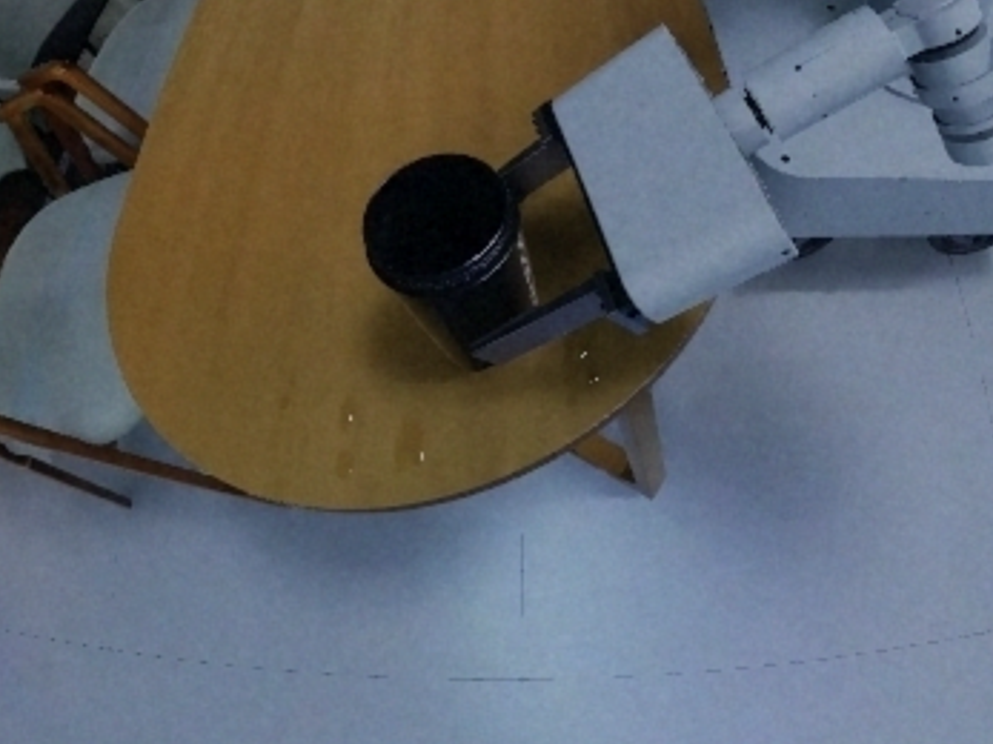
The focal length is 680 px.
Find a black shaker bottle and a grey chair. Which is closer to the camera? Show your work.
Black shaker bottle: pixel (416, 233), depth ≈ 40.9 cm
Grey chair: pixel (55, 290), depth ≈ 82.5 cm
Compare the depths: 40.9 < 82.5
Closer to the camera: black shaker bottle
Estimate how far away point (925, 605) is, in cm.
85.4
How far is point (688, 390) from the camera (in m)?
1.04
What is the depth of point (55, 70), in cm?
73.2
